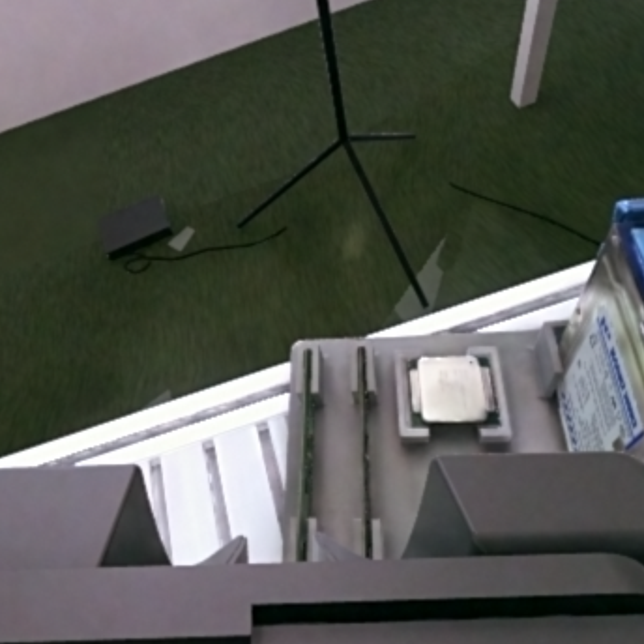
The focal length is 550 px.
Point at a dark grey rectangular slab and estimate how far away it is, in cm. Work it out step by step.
Location: (143, 218)
Opposite edges: (101, 241), (168, 213)
Size in the image = √((168 - 101)² + (241 - 213)²) = 73 px
Real size ≈ 21.6 cm
Distance = focal length · real size / size in the image = 550 · 21.6 / 73 = 162.7 cm
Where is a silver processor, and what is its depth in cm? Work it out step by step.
Location: (431, 386)
Opposite edges: (408, 393), (494, 389)
Size in the image = √((494 - 408)² + (393 - 389)²) = 86 px
Real size ≈ 5.2 cm
Distance = focal length · real size / size in the image = 550 · 5.2 / 86 = 33.3 cm
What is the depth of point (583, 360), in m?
0.278
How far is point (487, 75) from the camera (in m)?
1.705
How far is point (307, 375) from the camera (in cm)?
36.1
